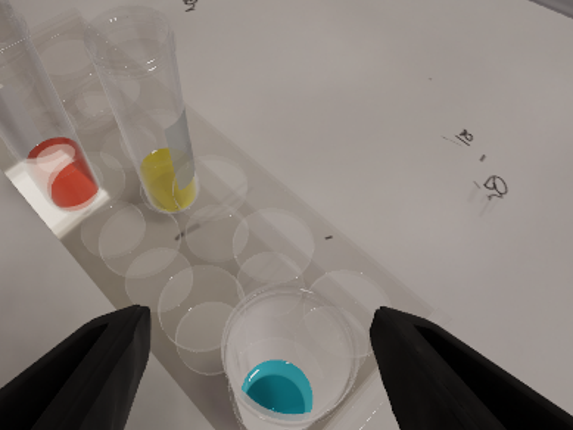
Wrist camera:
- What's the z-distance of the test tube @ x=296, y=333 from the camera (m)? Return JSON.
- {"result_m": 0.134}
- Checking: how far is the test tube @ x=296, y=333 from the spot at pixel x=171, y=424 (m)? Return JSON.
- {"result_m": 0.103}
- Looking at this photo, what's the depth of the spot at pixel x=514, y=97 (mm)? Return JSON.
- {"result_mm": 317}
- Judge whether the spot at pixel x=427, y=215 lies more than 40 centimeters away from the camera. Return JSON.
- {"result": false}
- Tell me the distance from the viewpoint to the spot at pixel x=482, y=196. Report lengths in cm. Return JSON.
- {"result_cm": 27.3}
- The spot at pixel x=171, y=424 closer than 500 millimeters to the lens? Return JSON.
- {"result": true}
